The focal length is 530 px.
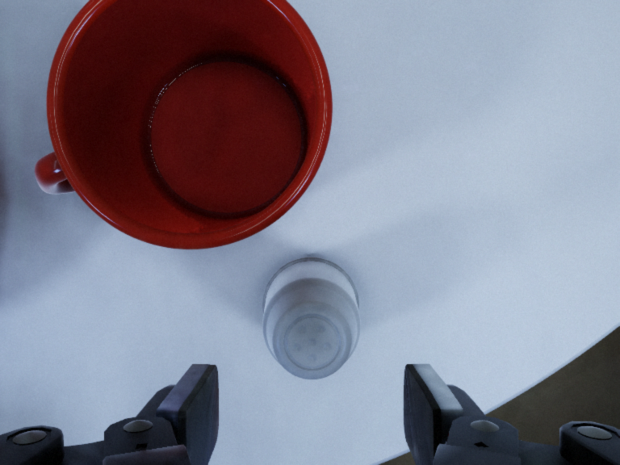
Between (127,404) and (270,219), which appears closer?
(270,219)

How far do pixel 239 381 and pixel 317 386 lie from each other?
3.8 centimetres

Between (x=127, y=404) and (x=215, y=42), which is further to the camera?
(x=127, y=404)

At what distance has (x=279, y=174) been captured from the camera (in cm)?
24.8

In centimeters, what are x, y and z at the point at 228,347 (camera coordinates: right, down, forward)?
(-4.0, 5.6, 25.6)

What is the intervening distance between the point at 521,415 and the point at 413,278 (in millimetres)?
894

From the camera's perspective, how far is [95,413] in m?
0.257

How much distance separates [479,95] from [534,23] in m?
0.043

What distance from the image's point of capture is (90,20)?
0.550 ft

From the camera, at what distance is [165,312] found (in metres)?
0.255

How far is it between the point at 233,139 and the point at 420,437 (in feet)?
0.542

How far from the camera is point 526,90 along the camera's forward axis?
0.250 metres

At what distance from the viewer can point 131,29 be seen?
0.189 m

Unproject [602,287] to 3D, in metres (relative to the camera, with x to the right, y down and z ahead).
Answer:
(0.142, 0.027, 0.255)

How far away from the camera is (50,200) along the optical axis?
9.90 inches

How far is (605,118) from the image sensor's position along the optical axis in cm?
25.1

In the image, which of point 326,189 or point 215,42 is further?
point 326,189
